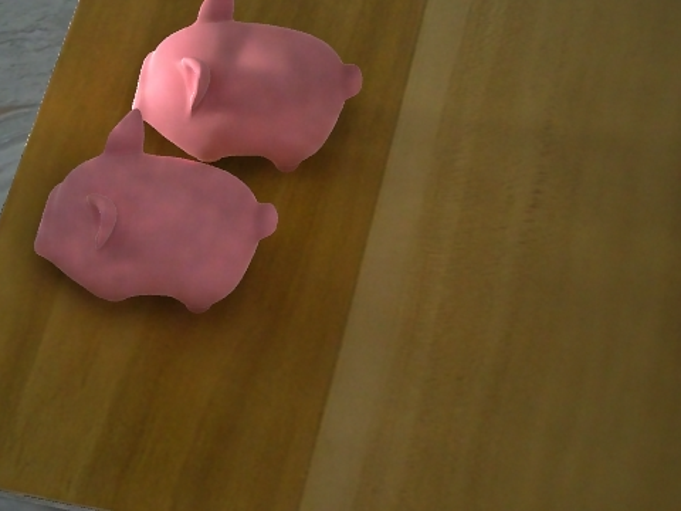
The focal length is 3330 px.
**Looking at this photo, what's the depth of the pink plastic toy at (301,83)?
1. 41.1 cm
2. 13.4 cm
3. 23.5 cm
4. 71.9 cm**
4.

**i need the depth for the surface at (3,156)
1. 64.8 cm
2. 96.7 cm**
2.

**How far off is the surface at (345,256) from whoever took this picture?
1. 35.8 cm
2. 17.9 cm
3. 71.7 cm**
3.

**distance from camera to the surface at (498,230)?
1. 72.8 cm
2. 38.6 cm**
1.

**Tell me how far into the scene the surface at (485,423) sits, measured from the camera.
1. 196.4 cm
2. 68.6 cm
3. 116.1 cm**
2.

